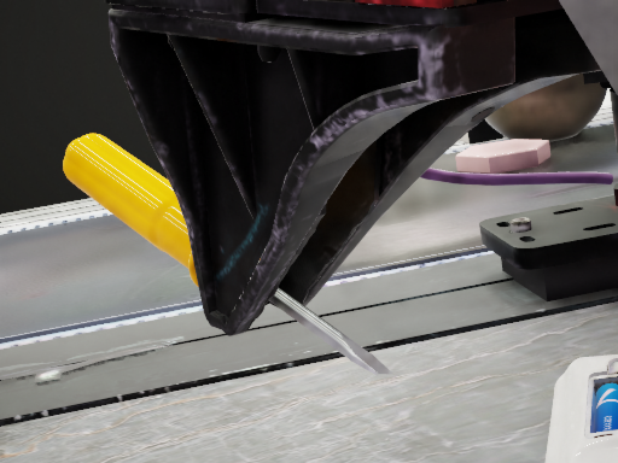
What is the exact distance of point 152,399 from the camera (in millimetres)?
525

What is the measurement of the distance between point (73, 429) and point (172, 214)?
0.698 feet

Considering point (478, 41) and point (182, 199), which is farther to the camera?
point (182, 199)

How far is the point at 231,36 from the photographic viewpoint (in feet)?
0.776

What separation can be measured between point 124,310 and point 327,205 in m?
0.400

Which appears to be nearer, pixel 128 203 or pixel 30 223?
pixel 128 203

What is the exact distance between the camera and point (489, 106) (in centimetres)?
25.5

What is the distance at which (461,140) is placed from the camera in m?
1.098

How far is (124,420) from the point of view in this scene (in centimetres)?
50.5

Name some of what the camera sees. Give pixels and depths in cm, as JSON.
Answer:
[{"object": "pink hexagonal block", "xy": [523, 157], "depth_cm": 89.6}]

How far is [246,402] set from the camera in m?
0.503

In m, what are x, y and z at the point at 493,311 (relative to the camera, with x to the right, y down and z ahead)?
(0.085, 0.037, 0.568)

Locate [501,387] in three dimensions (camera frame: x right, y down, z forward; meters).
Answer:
(0.074, 0.060, 0.473)

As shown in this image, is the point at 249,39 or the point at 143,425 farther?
the point at 143,425

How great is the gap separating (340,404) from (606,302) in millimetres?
151

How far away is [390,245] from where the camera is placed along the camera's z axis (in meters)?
0.724

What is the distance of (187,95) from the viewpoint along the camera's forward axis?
0.929 feet

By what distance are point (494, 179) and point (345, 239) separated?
42.1cm
